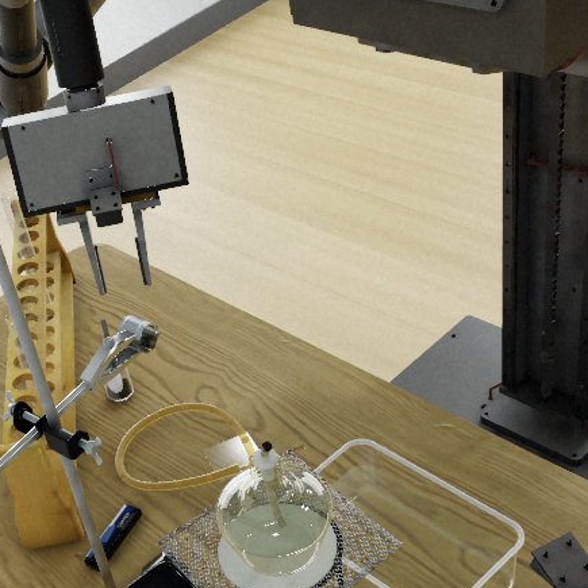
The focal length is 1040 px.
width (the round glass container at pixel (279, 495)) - 90 millimetres
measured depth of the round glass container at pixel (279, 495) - 803 millimetres
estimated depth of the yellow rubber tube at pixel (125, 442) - 1190 millimetres
